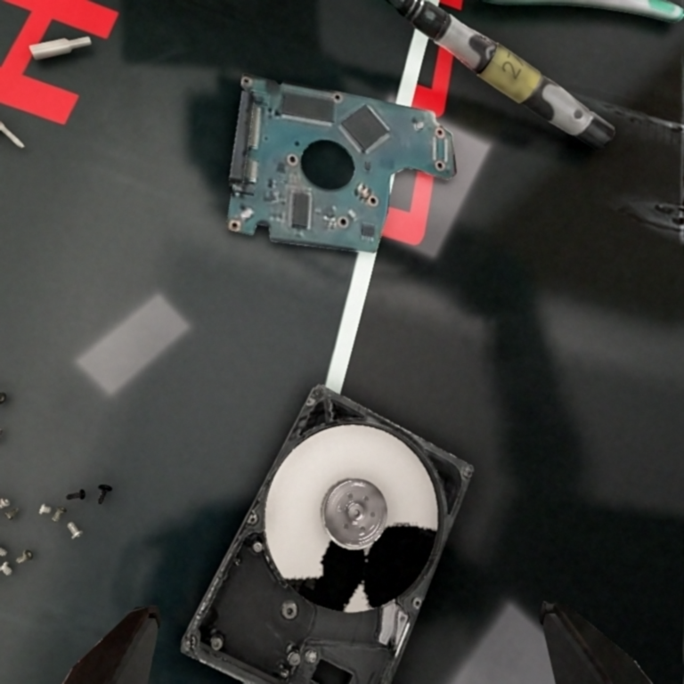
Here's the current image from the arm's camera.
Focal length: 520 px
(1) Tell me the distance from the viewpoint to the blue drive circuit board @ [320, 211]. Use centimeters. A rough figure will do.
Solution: 22
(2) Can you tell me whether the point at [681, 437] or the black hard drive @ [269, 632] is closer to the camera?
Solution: black hard drive @ [269, 632]
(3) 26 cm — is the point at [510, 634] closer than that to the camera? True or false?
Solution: true
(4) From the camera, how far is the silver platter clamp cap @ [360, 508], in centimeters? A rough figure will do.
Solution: 19
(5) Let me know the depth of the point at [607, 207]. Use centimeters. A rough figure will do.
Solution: 26
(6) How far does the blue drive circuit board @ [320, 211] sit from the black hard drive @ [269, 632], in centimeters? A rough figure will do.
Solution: 16
